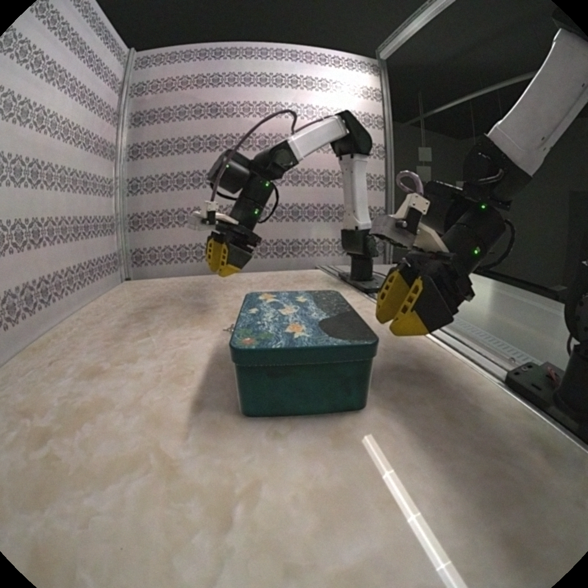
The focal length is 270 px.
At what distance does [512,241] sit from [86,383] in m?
0.555

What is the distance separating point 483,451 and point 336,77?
1.204m

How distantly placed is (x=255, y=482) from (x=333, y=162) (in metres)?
1.016

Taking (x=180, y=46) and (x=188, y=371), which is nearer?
(x=188, y=371)

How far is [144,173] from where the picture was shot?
31.59 inches

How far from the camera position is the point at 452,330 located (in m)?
0.406

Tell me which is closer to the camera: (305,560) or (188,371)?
(305,560)

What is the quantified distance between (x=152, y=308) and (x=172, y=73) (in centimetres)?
89.3

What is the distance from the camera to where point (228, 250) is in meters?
0.459

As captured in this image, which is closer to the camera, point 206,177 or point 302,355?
point 302,355

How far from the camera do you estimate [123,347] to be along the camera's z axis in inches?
13.85

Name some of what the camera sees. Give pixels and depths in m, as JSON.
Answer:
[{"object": "tin box", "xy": [312, 354], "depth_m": 0.211}]

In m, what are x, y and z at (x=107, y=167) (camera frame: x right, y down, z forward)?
(-0.636, -0.430, 0.694)

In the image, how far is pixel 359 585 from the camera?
7.9 centimetres

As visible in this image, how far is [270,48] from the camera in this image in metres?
0.745

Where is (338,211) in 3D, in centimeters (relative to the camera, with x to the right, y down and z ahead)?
(16.9, -31.5, 98.7)

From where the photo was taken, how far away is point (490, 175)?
0.713ft

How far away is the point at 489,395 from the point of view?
230 mm
